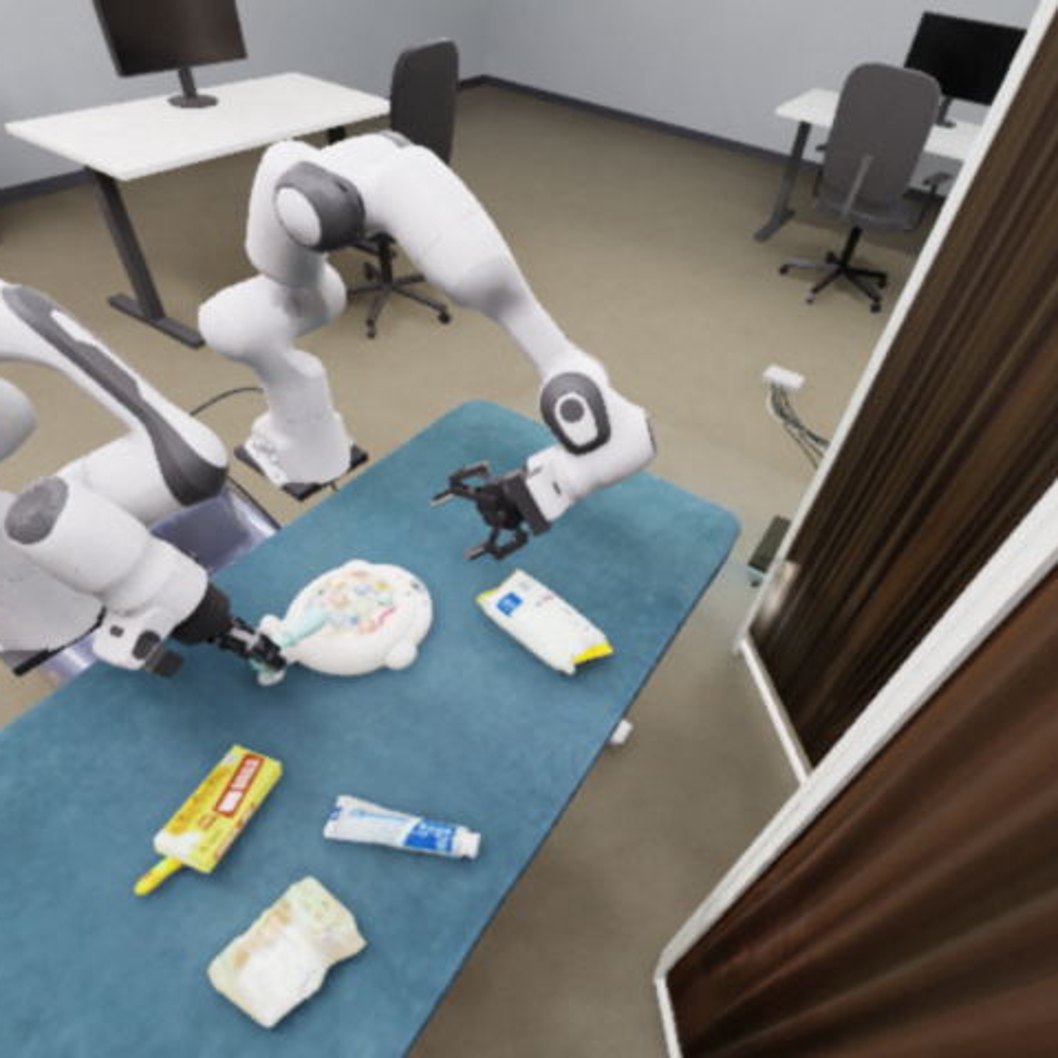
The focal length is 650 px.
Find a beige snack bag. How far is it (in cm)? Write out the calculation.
Pixel: (270, 975)
Edge pixels: (256, 921), (319, 989)
Apparent span = √((319 - 256)² + (989 - 921)²) = 93 px
Physical span ≈ 10.4 cm
Distance = focal length · physical span / apparent span = 650 · 10.4 / 93 = 72.7 cm
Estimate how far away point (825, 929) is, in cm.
69.5
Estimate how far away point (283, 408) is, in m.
1.170
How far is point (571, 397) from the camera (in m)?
0.848
